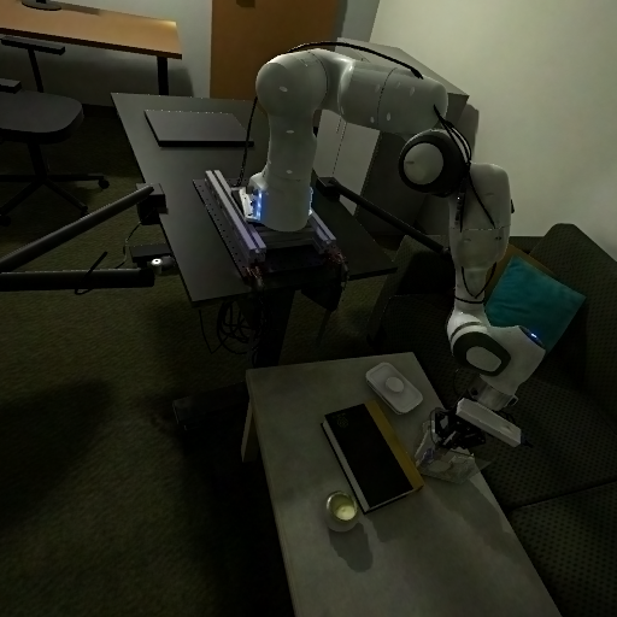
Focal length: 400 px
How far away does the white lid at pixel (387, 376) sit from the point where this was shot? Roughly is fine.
1.2 metres
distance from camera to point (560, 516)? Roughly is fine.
1.1 metres
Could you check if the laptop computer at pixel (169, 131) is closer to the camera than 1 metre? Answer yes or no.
No
